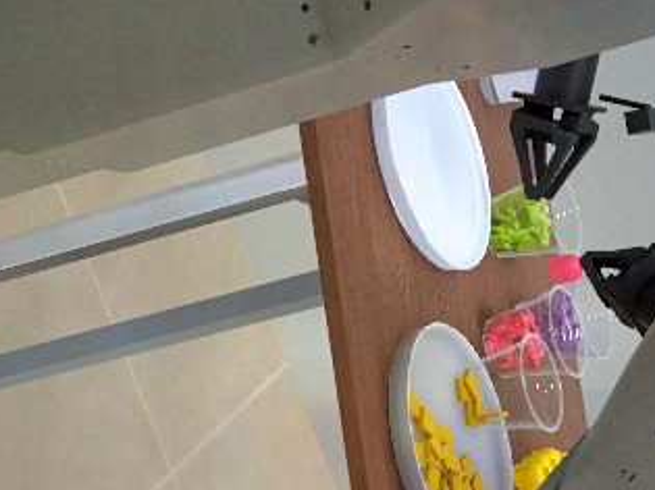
In the real scene, the white plate at column 452, row 208 and the clear plastic cup at column 525, row 401 are separated by 0.26 meters, point to point.
Between the white plate at column 452, row 208 and the spot at pixel column 439, row 40, the lens is nearest to the spot at pixel column 439, row 40.
The photo places the spot at pixel column 48, row 94 at a depth of 1.59 meters.
The spot at pixel column 637, row 445 has a depth from the camera of 1.51 meters.
In camera coordinates, the clear plastic cup at column 525, row 401 has a depth of 2.10 meters.
